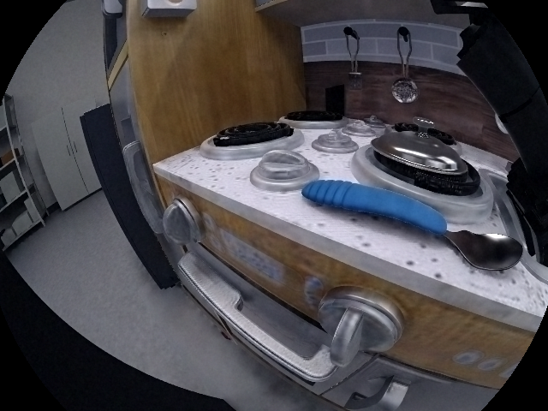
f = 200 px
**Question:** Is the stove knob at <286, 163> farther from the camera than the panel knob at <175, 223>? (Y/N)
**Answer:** N

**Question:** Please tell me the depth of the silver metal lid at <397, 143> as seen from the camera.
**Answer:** Approximately 12.1 cm

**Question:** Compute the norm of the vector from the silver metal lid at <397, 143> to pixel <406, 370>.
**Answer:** Approximately 18.0 cm

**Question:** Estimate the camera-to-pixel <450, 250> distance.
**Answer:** Approximately 7.0 cm

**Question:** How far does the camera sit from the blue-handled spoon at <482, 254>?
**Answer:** Approximately 6.0 cm

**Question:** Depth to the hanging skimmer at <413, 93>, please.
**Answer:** Approximately 24.7 cm

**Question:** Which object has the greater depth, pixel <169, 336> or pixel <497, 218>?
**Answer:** Pixel <169, 336>

